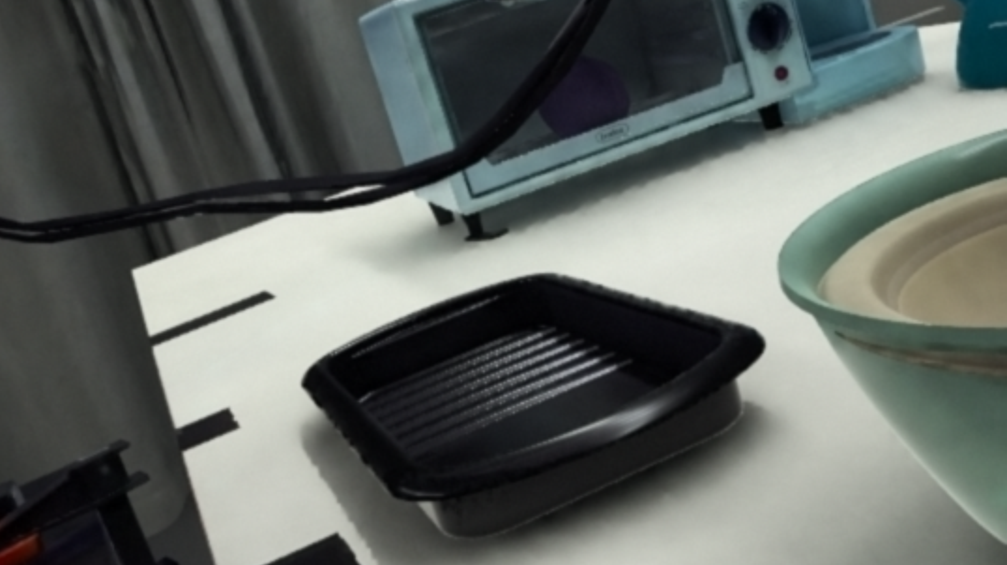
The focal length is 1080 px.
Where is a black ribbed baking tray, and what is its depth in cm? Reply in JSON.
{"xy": [538, 356], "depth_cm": 54.6}
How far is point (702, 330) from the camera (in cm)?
42.5
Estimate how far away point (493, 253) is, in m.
0.82
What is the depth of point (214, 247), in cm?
138.5
